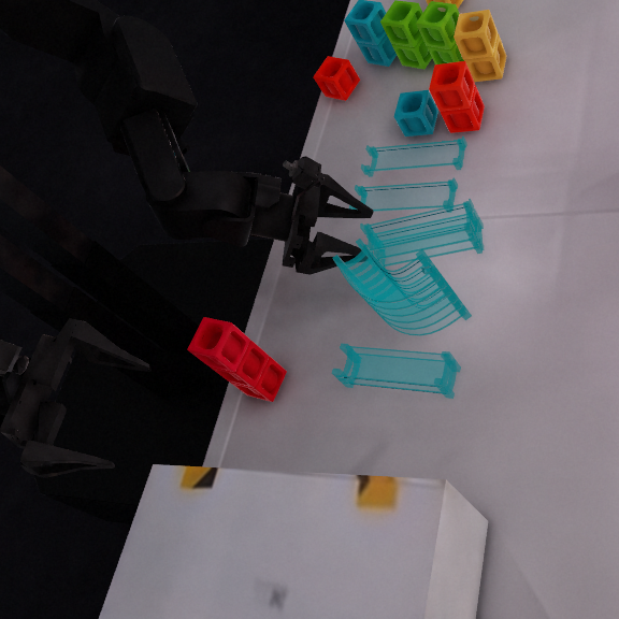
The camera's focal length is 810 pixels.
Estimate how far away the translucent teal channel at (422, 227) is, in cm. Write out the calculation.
Physical size: about 14.0 cm
Edges: (367, 240), (472, 216)
Size in the image = sqrt((472 - 367)^2 + (240 - 216)^2) = 108 px
Distance = focal length * physical size / size in the image = 810 * 14.0 / 108 = 105.0 cm
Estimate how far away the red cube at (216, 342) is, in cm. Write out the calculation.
Physical size: about 6.0 cm
Edges: (195, 332), (242, 355)
Size in the image = sqrt((242 - 195)^2 + (355 - 332)^2) = 52 px
Distance = focal length * physical size / size in the image = 810 * 6.0 / 52 = 93.5 cm
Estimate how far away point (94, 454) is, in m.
1.67
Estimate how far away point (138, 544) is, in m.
0.82
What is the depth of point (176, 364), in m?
1.63
